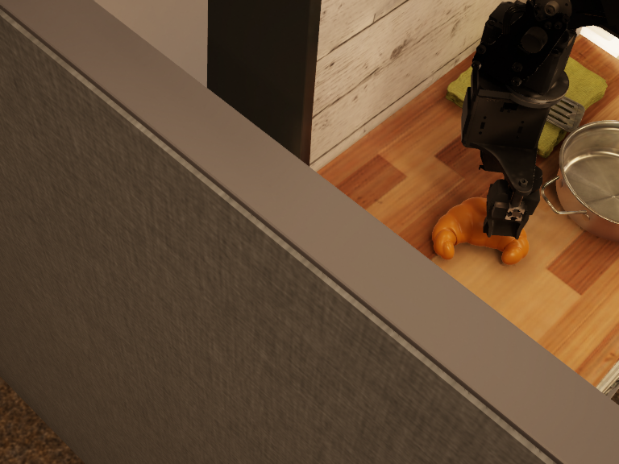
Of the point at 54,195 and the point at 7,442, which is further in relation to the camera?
the point at 7,442

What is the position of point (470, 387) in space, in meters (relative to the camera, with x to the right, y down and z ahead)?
(0.055, 0.053, 0.328)

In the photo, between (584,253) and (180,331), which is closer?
(180,331)

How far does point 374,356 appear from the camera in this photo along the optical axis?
1.188 feet

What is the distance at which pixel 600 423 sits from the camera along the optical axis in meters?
0.32

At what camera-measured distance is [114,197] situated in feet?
1.51

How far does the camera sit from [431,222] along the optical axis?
0.68m

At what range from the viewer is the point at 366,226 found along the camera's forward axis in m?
0.36

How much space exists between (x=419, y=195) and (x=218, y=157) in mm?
338

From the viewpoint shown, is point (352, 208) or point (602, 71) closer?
point (352, 208)

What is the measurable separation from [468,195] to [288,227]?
36.1 centimetres

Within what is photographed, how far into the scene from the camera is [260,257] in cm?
38.0

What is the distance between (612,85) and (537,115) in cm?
24.2

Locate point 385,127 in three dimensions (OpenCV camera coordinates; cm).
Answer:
(5.8, -7.9, 73.0)

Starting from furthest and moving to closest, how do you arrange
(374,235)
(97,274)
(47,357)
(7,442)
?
(7,442) → (47,357) → (97,274) → (374,235)

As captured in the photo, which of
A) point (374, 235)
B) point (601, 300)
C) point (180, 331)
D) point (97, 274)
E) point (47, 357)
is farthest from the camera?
point (47, 357)

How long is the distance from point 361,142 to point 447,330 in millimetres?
394

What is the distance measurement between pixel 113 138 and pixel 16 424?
797mm

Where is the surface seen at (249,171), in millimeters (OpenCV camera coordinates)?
(-23, -24, 374)

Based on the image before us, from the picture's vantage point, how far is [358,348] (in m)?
0.37

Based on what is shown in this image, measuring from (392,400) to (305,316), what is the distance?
0.155 feet

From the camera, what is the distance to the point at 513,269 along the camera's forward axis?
66.3 centimetres

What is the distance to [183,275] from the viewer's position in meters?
0.46
